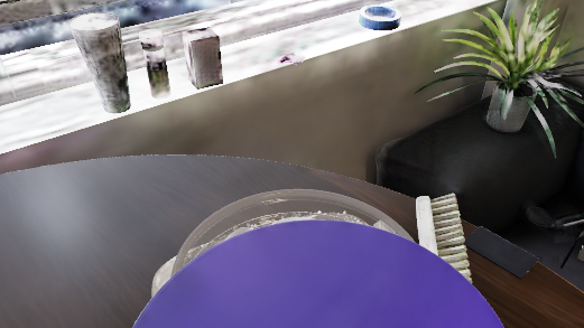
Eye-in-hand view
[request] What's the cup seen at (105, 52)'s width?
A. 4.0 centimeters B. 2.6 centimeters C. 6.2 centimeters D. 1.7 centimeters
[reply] C
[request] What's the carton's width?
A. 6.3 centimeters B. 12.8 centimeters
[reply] A
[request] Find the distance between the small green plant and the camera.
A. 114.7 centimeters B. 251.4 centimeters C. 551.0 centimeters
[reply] A
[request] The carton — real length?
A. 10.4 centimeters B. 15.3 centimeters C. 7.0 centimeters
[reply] A
